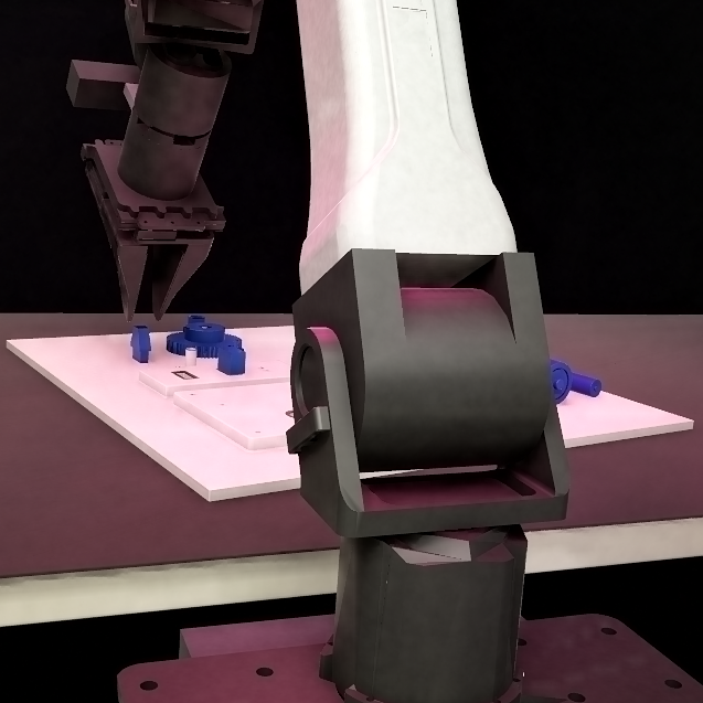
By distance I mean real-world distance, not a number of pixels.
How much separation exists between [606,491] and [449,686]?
290 mm

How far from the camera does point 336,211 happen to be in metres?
0.334

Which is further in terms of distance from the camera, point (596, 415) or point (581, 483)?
point (596, 415)

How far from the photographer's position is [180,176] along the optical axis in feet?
2.345

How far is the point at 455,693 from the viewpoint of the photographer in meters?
0.320

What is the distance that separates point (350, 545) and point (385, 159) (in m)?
0.127

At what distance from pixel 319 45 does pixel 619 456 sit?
38.3 cm

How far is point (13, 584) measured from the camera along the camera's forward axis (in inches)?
16.86

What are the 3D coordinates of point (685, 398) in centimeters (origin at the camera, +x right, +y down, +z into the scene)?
(27.0, 3.8, 82.4)

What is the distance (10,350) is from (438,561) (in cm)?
59.5

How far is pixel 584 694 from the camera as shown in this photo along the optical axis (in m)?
0.353

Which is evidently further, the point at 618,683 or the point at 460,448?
the point at 618,683

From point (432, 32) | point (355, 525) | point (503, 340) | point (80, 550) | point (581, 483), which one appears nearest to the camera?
point (355, 525)

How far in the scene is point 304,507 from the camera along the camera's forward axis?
1.720 feet

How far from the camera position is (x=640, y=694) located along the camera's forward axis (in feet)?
1.168

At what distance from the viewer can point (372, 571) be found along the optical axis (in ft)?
1.044

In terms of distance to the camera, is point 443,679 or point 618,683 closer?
point 443,679

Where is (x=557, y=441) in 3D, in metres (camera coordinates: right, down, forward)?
(0.069, 0.030, 0.339)

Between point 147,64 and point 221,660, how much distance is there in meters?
0.441

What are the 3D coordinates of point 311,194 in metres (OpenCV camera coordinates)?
(-0.015, -0.058, 0.372)

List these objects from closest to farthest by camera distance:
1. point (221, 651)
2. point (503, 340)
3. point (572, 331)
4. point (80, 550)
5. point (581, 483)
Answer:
point (503, 340) → point (221, 651) → point (80, 550) → point (581, 483) → point (572, 331)

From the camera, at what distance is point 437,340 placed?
0.320 metres

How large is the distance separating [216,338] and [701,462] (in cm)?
38.8
